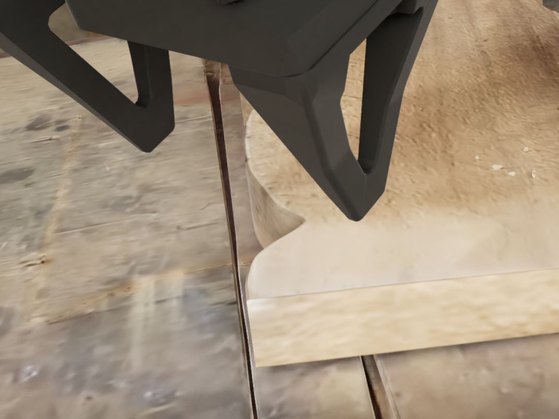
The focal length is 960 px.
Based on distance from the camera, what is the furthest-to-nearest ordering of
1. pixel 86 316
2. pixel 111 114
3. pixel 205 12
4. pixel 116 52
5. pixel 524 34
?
pixel 116 52 → pixel 524 34 → pixel 86 316 → pixel 111 114 → pixel 205 12

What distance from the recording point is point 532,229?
316mm

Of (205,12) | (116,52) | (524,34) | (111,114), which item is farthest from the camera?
(116,52)

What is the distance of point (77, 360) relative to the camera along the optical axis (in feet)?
1.112

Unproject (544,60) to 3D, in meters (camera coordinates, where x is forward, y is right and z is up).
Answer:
(0.446, 0.124, 0.070)

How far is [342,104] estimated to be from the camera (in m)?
0.422

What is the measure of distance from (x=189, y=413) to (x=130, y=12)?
5.52 inches

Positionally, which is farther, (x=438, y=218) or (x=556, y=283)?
(x=438, y=218)

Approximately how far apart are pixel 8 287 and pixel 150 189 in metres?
0.085

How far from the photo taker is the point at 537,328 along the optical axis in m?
0.309

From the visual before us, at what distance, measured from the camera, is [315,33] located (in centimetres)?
19.4

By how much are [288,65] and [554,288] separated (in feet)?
0.490

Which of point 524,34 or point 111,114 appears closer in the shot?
point 111,114

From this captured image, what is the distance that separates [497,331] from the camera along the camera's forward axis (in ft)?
1.015

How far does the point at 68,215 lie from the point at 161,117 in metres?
0.138

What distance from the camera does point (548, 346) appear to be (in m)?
0.307

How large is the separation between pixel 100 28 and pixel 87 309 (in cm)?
16.4

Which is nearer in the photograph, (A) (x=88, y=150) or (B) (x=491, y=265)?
(B) (x=491, y=265)

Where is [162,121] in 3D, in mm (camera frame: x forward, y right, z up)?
(315, -38, 29)

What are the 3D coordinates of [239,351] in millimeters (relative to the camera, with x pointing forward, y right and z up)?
(329, -14, -49)

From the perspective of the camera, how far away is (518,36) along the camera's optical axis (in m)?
0.480

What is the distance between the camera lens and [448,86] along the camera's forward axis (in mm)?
429

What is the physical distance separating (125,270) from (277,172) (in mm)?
75
